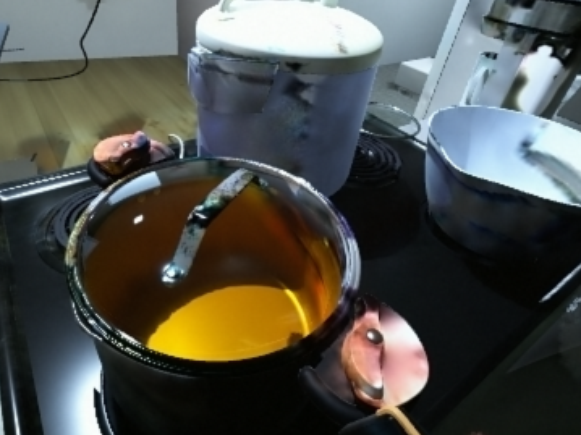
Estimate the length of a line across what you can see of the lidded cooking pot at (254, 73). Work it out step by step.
True size ≈ 23.3 cm
Endpoints: (190, 56), (367, 104)
Size in the image = √((367 - 190)² + (104 - 56)²) = 183 px
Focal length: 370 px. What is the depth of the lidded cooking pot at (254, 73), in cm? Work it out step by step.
Depth = focal length × true size / size in the image = 370 × 23.3 / 183 = 47.1 cm
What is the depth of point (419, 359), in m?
0.217
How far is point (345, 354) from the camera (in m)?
0.215
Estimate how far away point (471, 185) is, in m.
0.431
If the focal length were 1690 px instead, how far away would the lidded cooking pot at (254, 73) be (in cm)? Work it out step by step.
Depth = focal length × true size / size in the image = 1690 × 23.3 / 183 = 215.2 cm
